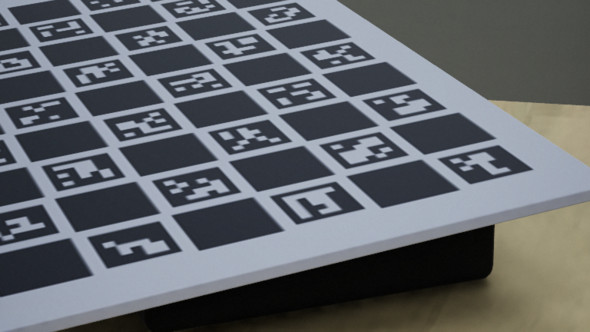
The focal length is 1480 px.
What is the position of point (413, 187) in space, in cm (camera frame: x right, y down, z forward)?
(2.5, 0.5, 31.4)

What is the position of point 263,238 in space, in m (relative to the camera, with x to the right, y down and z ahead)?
(-0.006, 0.015, 0.296)

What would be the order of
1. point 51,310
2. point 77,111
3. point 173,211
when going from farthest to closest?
point 77,111, point 173,211, point 51,310

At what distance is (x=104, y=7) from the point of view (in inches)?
17.33

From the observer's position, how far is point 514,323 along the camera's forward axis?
1.064 feet

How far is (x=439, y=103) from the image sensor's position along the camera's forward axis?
357 mm

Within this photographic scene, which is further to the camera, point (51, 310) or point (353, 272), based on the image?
point (353, 272)

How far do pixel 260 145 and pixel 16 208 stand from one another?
0.058m

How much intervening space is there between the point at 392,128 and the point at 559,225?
0.065 metres

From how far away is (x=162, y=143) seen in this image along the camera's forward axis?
13.53 inches

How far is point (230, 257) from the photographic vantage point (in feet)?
0.950

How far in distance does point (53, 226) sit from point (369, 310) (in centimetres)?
7.4

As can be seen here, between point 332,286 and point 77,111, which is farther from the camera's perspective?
point 77,111

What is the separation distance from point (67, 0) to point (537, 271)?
0.176m

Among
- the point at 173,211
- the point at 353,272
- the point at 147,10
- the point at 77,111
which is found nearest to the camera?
the point at 173,211

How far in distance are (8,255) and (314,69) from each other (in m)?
0.115

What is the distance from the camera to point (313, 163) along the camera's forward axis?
32.9 centimetres

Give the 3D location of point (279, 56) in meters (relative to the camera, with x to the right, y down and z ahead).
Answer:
(-0.004, -0.029, 0.393)

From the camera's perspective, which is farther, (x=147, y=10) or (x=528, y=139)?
(x=147, y=10)

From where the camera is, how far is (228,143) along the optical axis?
0.342 m

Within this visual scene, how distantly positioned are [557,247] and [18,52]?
156mm

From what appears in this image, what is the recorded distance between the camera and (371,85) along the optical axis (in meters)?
0.370

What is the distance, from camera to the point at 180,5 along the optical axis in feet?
1.436
